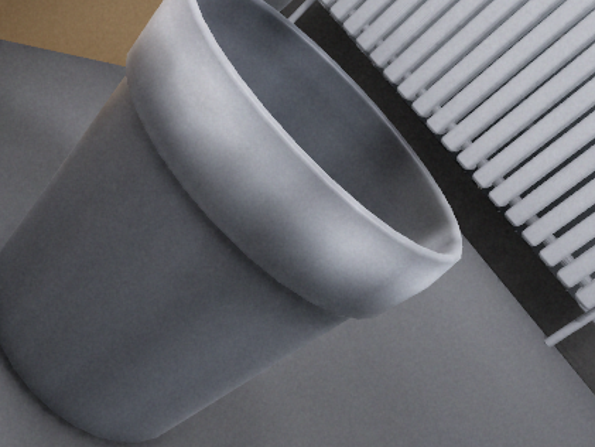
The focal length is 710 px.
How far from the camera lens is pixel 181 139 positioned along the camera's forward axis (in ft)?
1.365

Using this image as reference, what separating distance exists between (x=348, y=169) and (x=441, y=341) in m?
0.700

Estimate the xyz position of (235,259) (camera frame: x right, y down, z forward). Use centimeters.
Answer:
(-3.9, 2.2, 43.9)

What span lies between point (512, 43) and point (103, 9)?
1224 millimetres

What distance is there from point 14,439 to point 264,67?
361 millimetres

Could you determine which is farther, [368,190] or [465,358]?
[465,358]

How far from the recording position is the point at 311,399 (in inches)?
32.74

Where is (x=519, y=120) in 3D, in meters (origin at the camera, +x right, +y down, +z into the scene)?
(0.532, -0.251, 1.770)

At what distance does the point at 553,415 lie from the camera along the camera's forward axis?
147.7 cm

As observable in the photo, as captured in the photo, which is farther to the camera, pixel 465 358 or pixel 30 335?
pixel 465 358

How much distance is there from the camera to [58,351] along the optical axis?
1.657 feet

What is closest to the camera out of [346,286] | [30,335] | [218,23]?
[346,286]

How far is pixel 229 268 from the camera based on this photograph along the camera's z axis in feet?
1.455

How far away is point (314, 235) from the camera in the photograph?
0.414m

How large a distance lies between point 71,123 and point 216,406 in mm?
365

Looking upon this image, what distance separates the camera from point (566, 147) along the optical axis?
1732mm

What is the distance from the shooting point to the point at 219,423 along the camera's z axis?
0.680 meters
